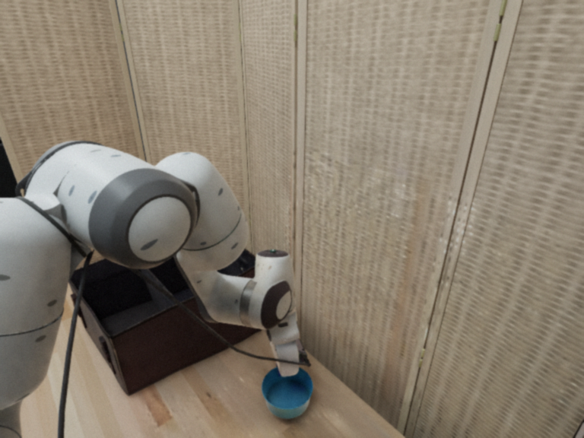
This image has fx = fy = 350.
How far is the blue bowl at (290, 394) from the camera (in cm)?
80.7
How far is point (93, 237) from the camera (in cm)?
32.9
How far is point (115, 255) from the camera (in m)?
0.33
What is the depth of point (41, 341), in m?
0.34
